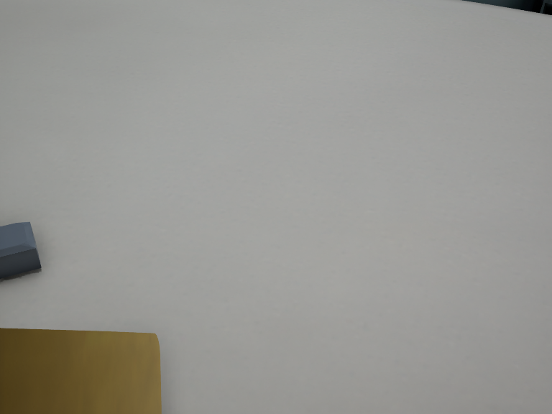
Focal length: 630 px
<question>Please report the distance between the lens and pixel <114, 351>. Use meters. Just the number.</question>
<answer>0.063</answer>
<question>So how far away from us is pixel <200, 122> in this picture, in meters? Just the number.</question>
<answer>0.177</answer>
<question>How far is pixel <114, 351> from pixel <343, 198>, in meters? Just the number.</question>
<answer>0.095</answer>
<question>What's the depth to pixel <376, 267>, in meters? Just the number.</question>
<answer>0.133</answer>
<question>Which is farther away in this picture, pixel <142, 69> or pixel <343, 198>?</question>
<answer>pixel <142, 69></answer>
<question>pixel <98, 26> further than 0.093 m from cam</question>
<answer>yes</answer>
